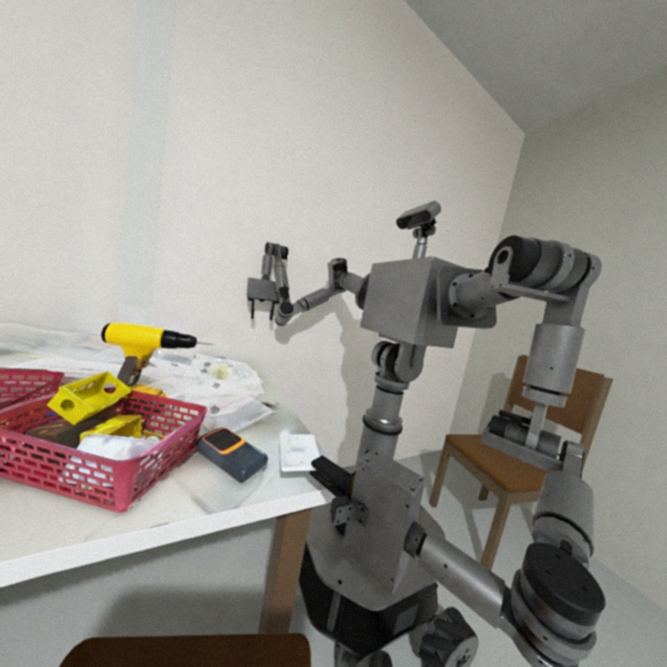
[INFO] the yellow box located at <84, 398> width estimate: 2.5 inches.
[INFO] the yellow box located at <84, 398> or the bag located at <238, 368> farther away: The bag.
